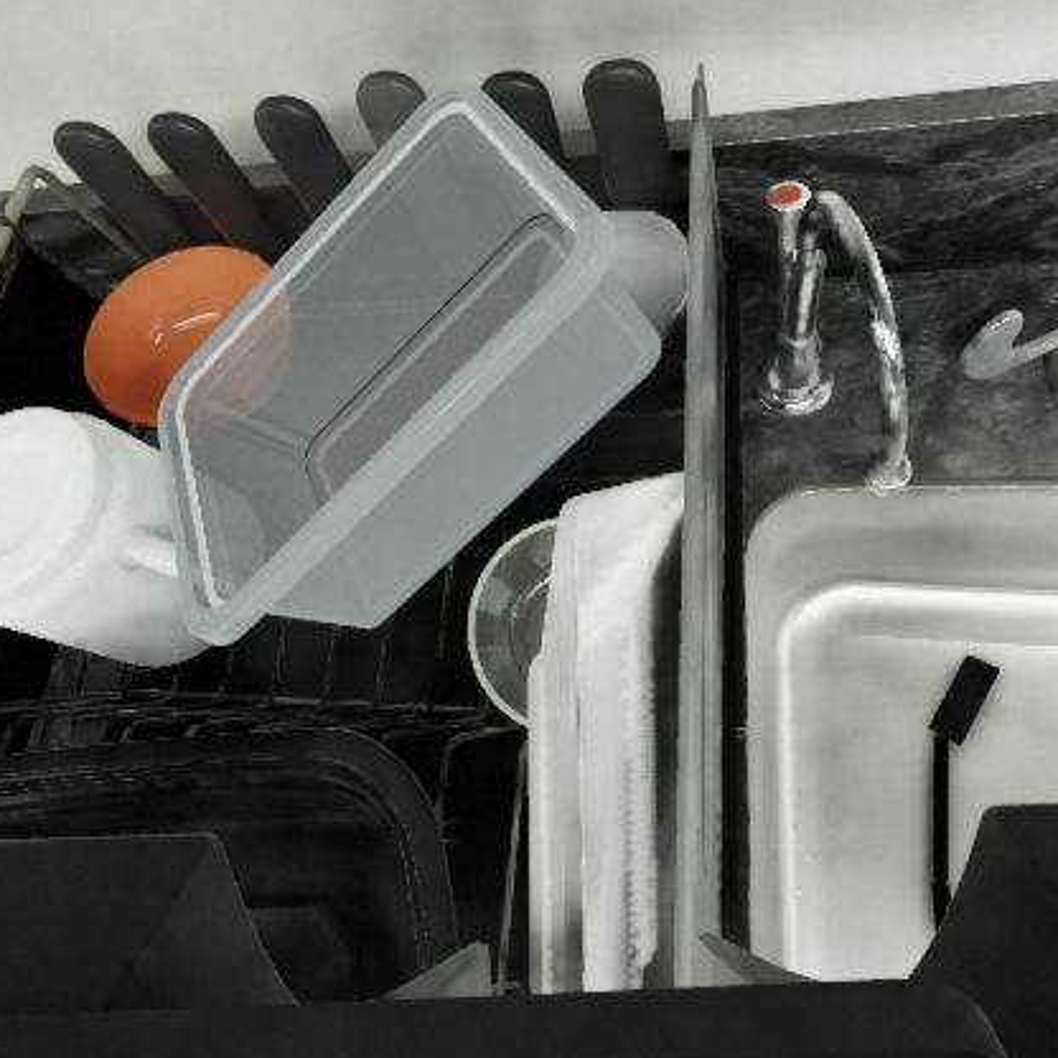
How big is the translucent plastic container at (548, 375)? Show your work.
Actual size ≈ 17.9 cm
Edge pixels: (178, 580), (582, 193)
Size in pixels = √((582 - 178)² + (580 - 193)²) = 559 px
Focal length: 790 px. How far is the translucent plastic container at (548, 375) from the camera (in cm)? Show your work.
Depth = focal length · actual size / size in pixels = 790 · 17.9 / 559 = 25.3 cm
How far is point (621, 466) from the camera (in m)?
0.385
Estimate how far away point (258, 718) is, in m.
0.282
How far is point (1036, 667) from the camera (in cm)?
46.2
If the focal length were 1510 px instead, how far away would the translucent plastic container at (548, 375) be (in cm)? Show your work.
Depth = focal length · actual size / size in pixels = 1510 · 17.9 / 559 = 48.4 cm
